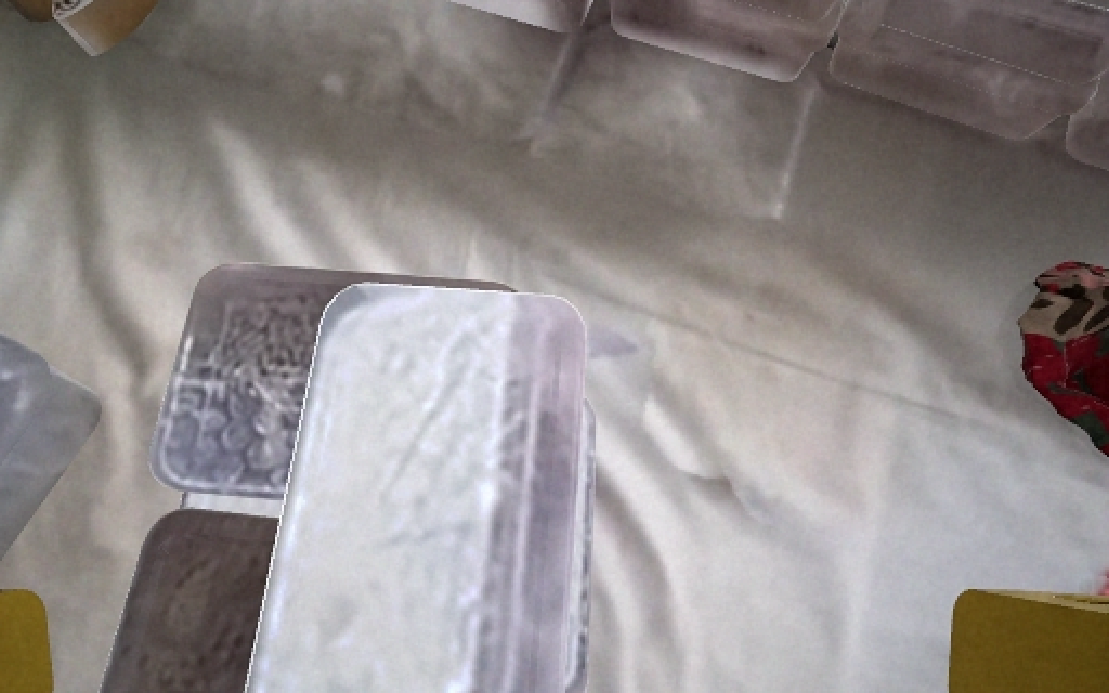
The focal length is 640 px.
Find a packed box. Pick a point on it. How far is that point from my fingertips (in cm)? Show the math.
Where the fingertips would meet: pixel (501, 632), depth: about 6.9 cm
Packed box: pixel (410, 587), depth: about 17.6 cm
Forward = object depth - fingertip depth = 17.6 - 6.9 = 10.7 cm
Right of the fingertips: about -3.4 cm
Down from the fingertips: about 3.6 cm
Straight-line distance = sqrt(forward^2 + right^2 + down^2) = sqrt(10.7^2 + (-3.4)^2 + 3.6^2) = 11.8 cm
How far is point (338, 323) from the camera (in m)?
0.198
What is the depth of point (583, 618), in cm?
25.8
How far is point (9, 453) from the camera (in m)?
0.200
